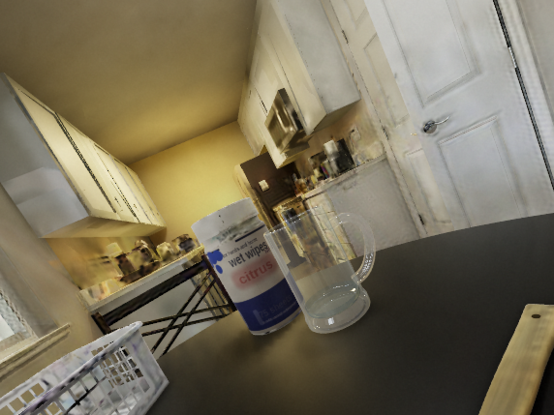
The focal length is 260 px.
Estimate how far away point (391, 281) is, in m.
0.383
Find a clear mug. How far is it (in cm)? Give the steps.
Location: (325, 297)
Edges: (307, 210), (360, 318)
Span in pixels = √((360 - 307)² + (318 - 210)²) = 120 px
Real span ≈ 15.0 cm
Distance from the camera = focal length × real span / span in pixels = 260 × 15.0 / 120 = 32.5 cm
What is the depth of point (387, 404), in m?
0.201
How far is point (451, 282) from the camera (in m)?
0.308
